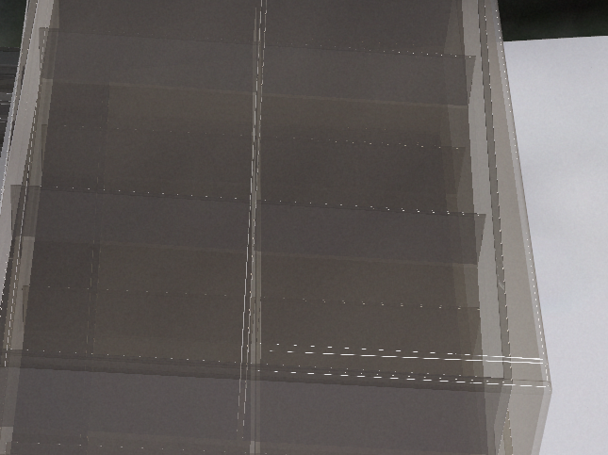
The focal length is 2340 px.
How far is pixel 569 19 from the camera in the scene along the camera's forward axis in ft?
6.52

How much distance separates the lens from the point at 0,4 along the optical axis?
1.94 metres

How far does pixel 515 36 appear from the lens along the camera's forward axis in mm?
1961

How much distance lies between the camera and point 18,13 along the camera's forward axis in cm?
193.0

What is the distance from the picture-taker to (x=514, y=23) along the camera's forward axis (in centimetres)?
197.6

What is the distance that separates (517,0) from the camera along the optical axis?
2.00m

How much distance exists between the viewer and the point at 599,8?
2002 millimetres

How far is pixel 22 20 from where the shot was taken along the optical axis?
192.4 centimetres
